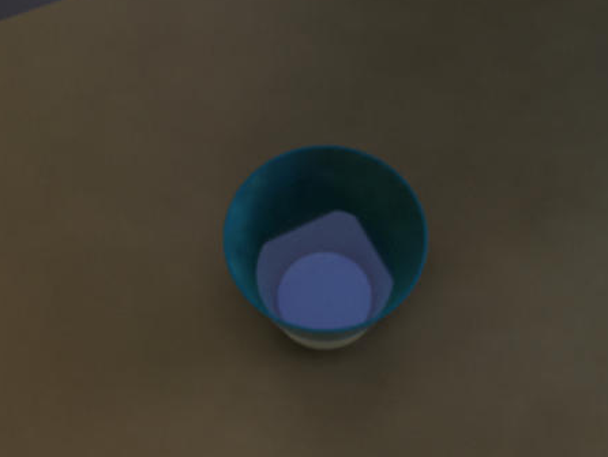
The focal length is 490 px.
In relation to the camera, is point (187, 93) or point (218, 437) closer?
point (218, 437)

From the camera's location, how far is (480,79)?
1.045 feet

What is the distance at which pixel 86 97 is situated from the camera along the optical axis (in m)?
0.322

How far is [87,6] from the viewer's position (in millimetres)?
356

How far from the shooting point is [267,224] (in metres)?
0.225

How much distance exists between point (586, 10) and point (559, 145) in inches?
4.59

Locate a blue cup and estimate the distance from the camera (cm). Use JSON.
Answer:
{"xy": [303, 250], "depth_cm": 22.8}

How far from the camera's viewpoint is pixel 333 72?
32.5 cm

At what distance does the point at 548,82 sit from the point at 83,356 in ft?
1.044

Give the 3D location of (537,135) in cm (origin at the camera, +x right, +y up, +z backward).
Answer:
(14.3, 5.6, -29.9)

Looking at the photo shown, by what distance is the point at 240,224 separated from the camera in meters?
0.201

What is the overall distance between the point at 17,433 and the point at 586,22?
41.9 cm

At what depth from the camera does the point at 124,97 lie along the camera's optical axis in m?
0.321

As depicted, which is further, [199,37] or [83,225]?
[199,37]

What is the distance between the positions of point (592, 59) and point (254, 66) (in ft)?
0.726

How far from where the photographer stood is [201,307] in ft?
0.858

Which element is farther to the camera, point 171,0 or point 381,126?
point 171,0

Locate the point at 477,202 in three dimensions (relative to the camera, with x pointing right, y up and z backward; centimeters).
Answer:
(10.0, 1.5, -28.2)
